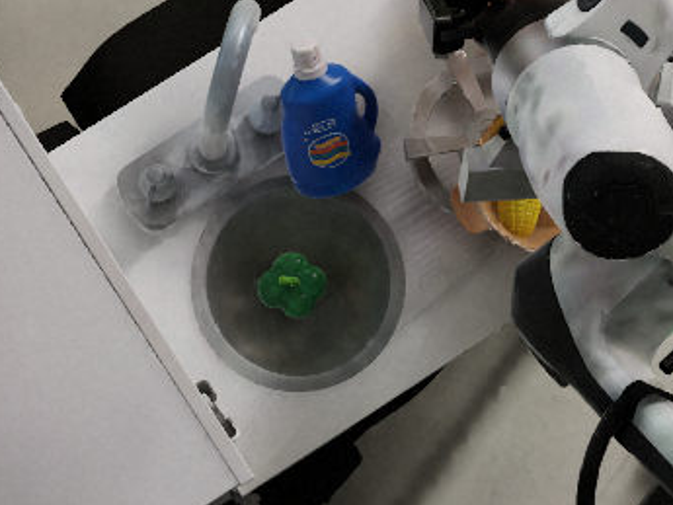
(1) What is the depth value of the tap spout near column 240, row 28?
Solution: Approximately 1.20 metres.
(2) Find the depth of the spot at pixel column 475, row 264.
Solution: Approximately 1.36 metres.
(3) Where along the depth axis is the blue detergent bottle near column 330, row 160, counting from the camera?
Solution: Approximately 1.30 metres.
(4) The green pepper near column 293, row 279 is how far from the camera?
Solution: Approximately 1.33 metres.
